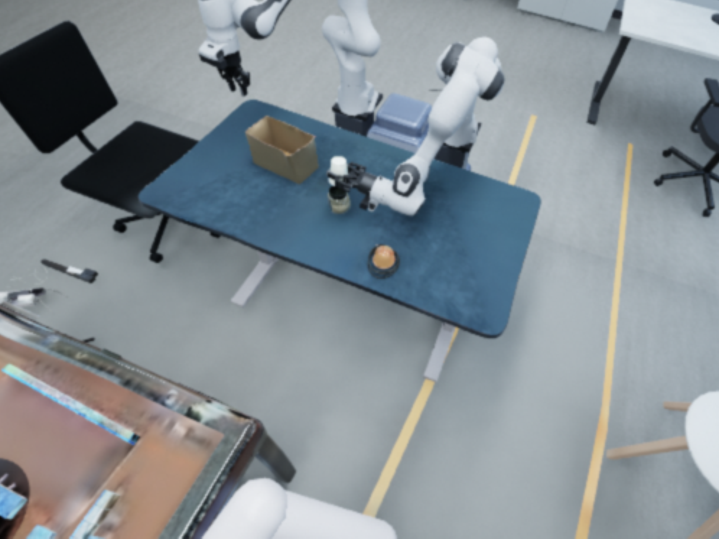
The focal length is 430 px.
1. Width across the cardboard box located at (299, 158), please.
Just about 0.20 metres.
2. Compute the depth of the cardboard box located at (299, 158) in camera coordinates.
Maybe 1.63 metres.
